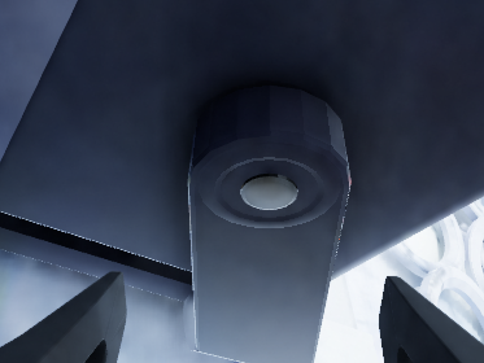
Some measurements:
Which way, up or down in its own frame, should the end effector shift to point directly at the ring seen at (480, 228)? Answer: Down
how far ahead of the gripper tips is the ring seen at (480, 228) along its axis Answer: 181 mm
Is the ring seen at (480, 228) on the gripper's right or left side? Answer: Right
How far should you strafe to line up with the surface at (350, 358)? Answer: Right: 44 mm
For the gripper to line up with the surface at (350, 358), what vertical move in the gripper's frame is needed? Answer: Down: 106 mm
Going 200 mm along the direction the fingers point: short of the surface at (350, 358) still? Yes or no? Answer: No
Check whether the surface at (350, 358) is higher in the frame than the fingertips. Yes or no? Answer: No
